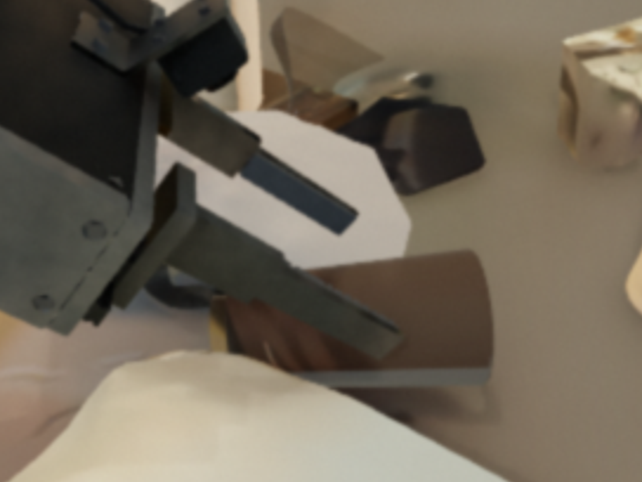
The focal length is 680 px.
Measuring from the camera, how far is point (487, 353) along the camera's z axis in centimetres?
27.0

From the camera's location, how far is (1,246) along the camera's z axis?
0.145 m

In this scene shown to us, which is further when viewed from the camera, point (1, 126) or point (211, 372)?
point (211, 372)

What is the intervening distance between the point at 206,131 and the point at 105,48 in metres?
0.076

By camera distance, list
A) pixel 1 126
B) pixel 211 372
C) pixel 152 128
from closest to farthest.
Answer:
pixel 1 126 → pixel 152 128 → pixel 211 372

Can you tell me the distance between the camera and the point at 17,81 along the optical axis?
15.3 cm

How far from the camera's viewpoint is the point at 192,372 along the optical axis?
225mm

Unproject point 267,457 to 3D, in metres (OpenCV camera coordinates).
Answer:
(-0.015, 0.061, 0.188)

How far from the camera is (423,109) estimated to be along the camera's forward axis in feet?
1.589

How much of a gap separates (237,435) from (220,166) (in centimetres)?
12.0

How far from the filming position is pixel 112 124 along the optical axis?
17.1cm

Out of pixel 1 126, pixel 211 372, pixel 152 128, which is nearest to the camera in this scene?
pixel 1 126

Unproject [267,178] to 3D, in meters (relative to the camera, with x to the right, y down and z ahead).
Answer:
(-0.023, -0.025, 0.279)

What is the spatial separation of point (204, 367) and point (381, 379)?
8.0 centimetres

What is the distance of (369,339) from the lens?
0.773 feet

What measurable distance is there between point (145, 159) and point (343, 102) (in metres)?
0.326

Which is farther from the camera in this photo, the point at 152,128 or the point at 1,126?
the point at 152,128

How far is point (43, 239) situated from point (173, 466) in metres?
0.070

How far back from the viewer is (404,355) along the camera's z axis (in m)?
0.270

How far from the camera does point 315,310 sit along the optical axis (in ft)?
0.731

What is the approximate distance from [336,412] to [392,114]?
29.0cm

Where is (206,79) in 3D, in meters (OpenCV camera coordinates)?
(-0.035, -0.048, 0.203)
